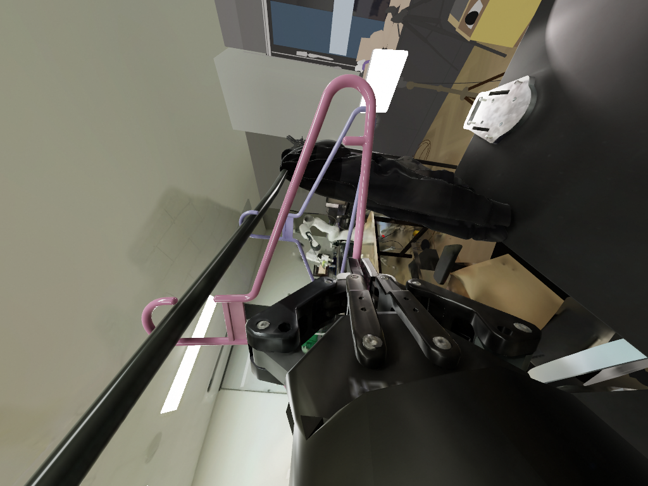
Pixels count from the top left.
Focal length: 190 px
more distant of the metal plate at (507,112) / the purple hanger at (288,237): metal plate
camera-to-black hanging rod at (74,458) distance (cm): 11
deeper of the pink hanger at (233,323) and the black garment at (403,200): black garment
depth to the spot at (261,343) (cm): 8
closer to camera (the spot at (449,231) vs the spot at (537,467)): spot at (537,467)
